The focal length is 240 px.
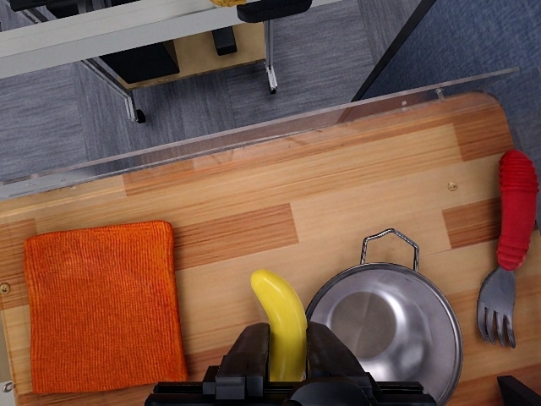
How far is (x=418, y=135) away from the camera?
18.0cm

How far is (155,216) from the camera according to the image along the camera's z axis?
177 millimetres

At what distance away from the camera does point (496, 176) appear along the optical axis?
0.179 m

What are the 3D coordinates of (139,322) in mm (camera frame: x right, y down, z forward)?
(-91, 83, 166)

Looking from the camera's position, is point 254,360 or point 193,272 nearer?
point 254,360

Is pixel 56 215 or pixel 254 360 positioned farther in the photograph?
pixel 56 215

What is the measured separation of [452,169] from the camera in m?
0.179

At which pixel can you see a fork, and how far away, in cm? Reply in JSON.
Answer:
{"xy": [518, 239], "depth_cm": 16.4}

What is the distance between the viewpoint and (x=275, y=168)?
0.179 m

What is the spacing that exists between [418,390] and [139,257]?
170 mm

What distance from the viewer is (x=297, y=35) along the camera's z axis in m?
0.809

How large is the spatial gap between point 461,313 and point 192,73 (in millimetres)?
804

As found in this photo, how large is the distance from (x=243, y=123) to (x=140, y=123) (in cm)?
33.3

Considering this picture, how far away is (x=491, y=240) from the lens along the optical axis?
0.176 m

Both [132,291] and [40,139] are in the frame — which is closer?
[132,291]

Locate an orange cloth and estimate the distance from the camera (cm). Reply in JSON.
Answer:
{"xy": [112, 289], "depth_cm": 16.9}

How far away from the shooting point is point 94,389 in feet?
0.536

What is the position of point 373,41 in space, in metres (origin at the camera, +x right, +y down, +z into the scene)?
(0.348, -0.549, 0.808)

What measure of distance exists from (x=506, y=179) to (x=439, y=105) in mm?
70
